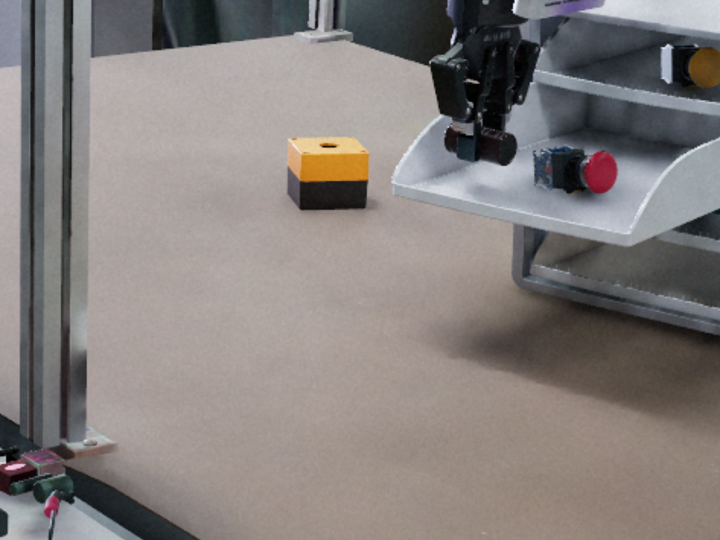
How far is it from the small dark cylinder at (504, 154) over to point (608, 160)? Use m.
0.09 m
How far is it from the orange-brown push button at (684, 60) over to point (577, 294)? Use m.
0.25 m
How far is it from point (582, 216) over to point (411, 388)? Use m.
0.21 m
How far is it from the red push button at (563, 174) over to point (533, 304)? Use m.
0.21 m
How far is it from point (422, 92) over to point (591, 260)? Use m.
0.82 m
